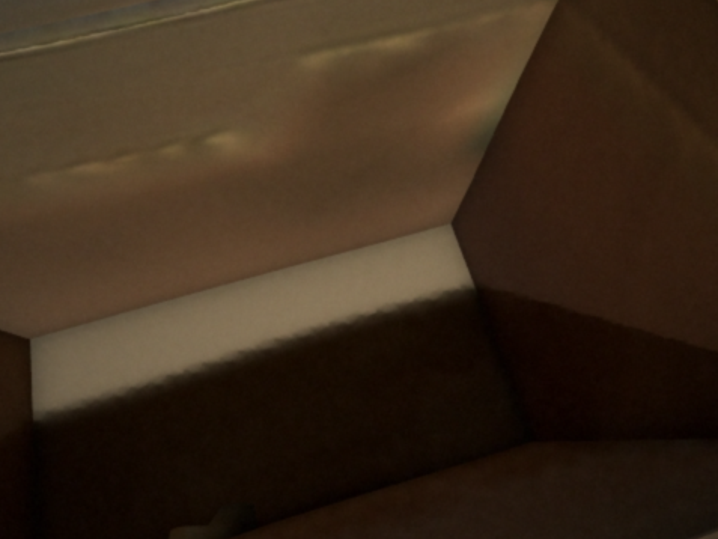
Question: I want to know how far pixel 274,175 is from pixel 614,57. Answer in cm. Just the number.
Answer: 13.7

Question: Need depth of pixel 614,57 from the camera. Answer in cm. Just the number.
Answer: 14.4

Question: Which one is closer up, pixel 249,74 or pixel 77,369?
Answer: pixel 249,74

